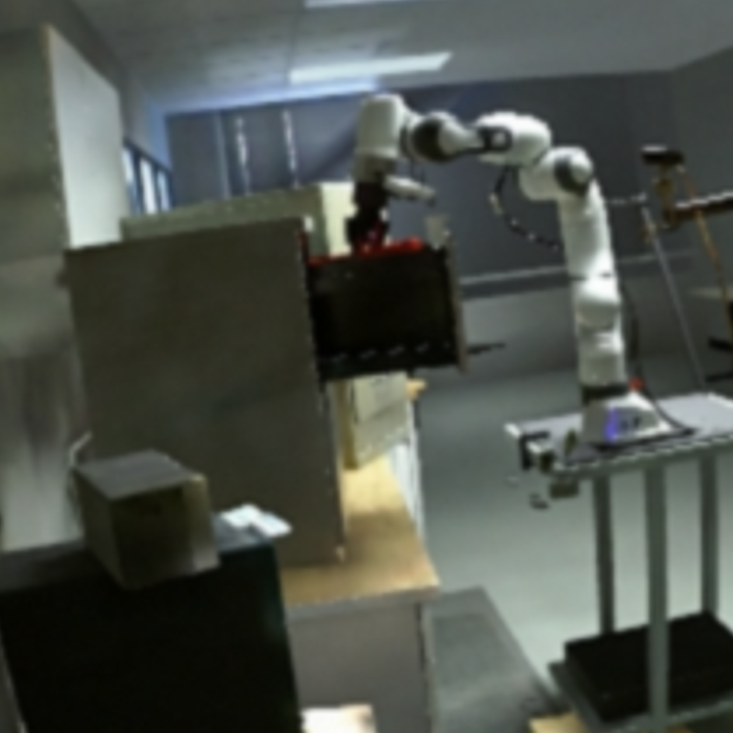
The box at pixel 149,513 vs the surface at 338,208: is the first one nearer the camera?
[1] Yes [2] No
1
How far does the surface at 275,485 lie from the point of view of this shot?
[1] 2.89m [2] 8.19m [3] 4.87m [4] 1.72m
4
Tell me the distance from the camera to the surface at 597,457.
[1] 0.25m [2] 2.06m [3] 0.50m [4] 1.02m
2
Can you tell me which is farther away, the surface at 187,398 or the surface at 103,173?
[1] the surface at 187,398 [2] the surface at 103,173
2
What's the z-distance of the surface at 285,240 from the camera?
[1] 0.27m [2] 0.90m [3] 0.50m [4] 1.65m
4
